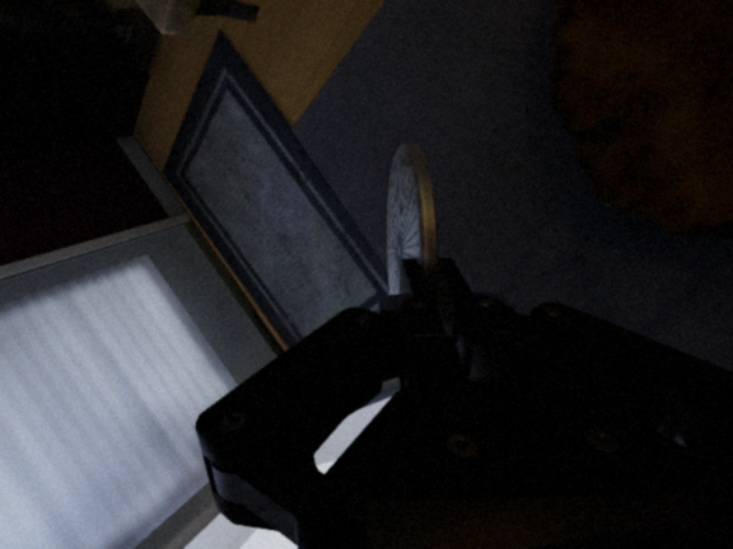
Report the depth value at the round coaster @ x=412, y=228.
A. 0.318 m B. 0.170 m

B. 0.170 m

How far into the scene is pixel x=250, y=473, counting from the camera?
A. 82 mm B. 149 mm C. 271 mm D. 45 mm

A. 82 mm

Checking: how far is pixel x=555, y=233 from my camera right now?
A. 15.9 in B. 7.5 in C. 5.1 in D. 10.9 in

D. 10.9 in

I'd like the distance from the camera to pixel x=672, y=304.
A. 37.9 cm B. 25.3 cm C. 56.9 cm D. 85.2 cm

B. 25.3 cm

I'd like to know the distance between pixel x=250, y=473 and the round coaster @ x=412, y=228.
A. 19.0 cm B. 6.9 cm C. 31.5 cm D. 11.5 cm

D. 11.5 cm

